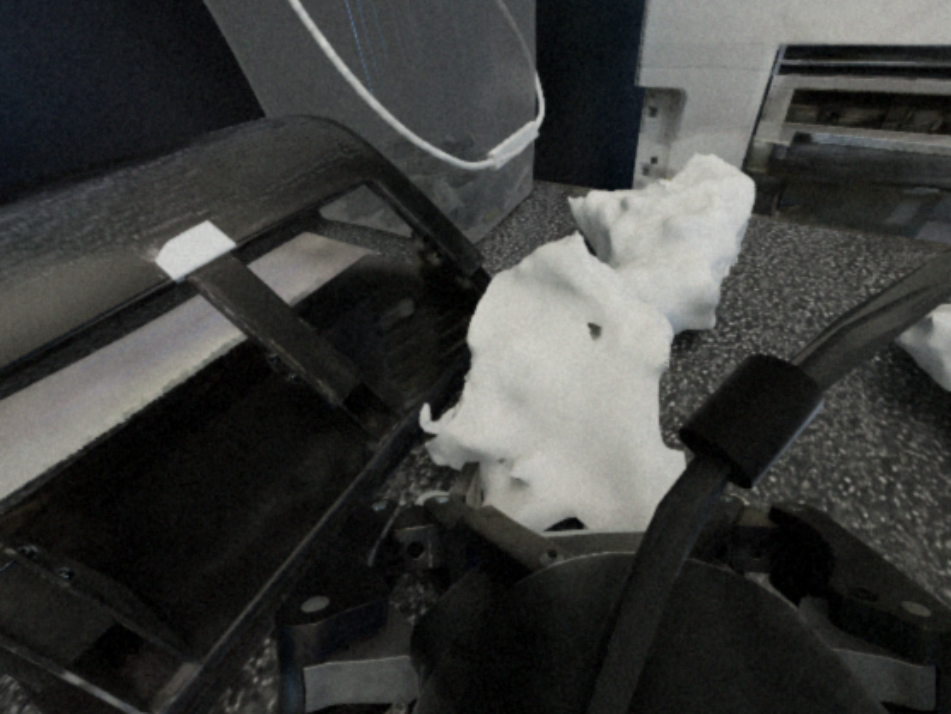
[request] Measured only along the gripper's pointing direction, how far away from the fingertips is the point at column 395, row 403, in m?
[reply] 0.026 metres
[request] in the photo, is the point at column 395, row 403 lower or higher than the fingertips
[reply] higher
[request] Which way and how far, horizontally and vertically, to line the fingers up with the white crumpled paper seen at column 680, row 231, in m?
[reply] right by 0.071 metres, up by 0.128 metres
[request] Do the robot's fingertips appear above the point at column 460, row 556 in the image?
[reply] yes
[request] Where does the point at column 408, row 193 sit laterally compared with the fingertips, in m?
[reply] left by 0.092 metres
